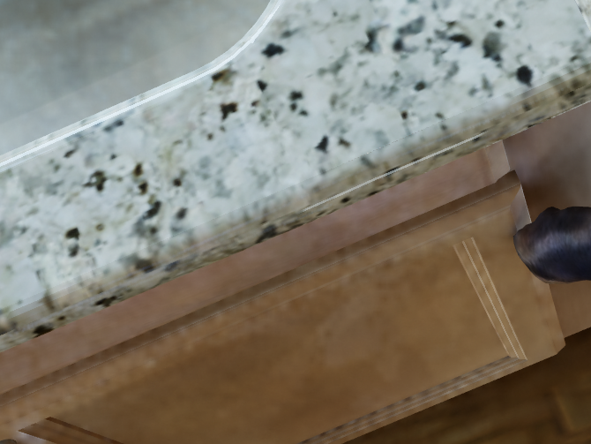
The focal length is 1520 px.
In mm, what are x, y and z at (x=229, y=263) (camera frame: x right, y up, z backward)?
(-39, -25, -902)

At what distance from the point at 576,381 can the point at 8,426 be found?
2.518 ft

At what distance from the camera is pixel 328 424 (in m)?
1.47

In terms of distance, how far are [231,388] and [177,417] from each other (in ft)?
0.19

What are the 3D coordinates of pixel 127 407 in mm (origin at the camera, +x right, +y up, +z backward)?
(-126, -139, -1149)

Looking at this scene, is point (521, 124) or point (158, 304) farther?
point (158, 304)

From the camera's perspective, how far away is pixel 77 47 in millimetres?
1106

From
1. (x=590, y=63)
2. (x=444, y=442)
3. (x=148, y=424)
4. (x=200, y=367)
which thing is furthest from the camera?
(x=444, y=442)

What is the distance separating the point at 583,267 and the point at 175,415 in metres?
0.40

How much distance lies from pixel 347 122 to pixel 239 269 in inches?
6.65

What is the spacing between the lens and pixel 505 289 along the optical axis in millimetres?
1194

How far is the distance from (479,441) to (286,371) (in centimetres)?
47.5

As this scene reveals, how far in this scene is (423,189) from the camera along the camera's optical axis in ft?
2.97

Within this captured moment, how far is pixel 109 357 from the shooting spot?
101.8cm

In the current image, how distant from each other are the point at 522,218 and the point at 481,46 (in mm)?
289

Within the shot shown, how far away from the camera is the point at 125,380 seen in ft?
3.43

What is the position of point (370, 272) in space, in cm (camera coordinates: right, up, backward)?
(5.0, -3.4, -101.6)

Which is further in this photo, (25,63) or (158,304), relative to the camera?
(25,63)

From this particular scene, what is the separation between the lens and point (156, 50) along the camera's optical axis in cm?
109.0

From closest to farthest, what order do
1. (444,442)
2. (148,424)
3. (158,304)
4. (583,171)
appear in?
(158,304) < (583,171) < (148,424) < (444,442)

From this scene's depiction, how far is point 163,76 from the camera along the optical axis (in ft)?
3.55

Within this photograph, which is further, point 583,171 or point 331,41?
point 583,171

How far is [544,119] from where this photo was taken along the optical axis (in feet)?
2.55
